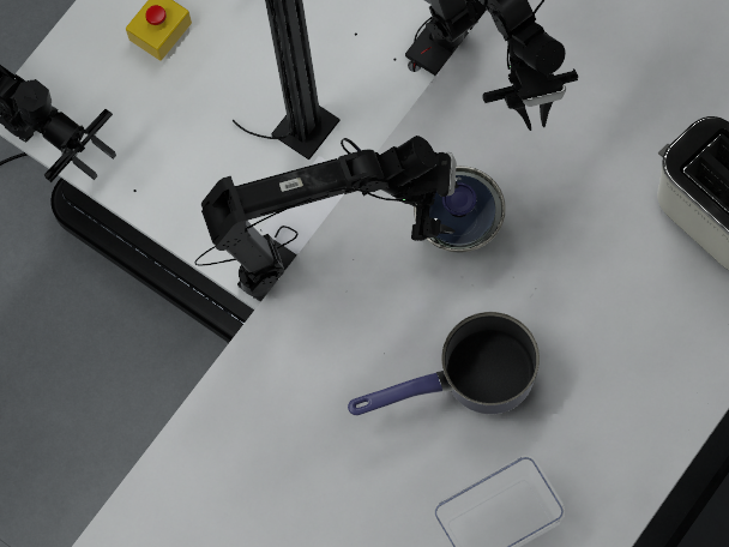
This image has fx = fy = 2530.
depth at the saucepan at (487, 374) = 4.55 m.
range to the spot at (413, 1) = 4.83 m.
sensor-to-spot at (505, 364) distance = 4.56 m.
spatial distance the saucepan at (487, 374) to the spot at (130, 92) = 0.88 m.
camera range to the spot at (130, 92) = 4.80 m.
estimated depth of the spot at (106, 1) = 4.86 m.
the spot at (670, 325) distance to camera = 4.57 m.
